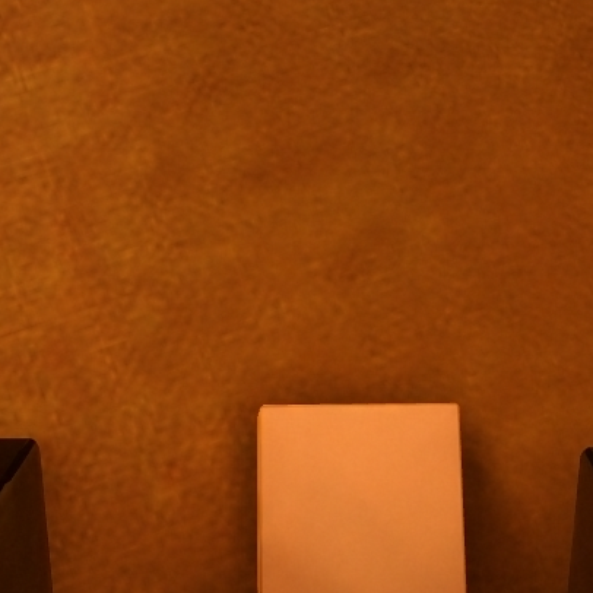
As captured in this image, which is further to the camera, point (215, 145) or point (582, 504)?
point (215, 145)

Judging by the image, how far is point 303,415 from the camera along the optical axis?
4.80 inches

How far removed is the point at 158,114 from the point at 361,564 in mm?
77

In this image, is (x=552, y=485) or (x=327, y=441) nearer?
(x=327, y=441)

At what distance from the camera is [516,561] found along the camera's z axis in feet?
0.482

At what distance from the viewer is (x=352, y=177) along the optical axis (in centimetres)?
15.6

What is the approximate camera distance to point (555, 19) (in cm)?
16.4

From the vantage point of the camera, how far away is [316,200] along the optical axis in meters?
0.155

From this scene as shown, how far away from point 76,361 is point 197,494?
0.027 meters

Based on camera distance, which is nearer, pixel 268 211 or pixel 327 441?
pixel 327 441

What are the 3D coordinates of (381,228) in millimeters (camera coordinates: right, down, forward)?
(14, -11, 155)

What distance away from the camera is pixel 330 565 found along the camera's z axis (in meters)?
0.119

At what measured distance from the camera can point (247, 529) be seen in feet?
0.479

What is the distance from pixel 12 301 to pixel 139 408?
0.025 metres

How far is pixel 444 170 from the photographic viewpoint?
0.157 m

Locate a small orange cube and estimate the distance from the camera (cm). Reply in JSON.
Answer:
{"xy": [351, 517], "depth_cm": 12.0}

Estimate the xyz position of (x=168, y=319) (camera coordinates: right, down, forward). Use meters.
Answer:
(-0.019, 0.003, 0.150)
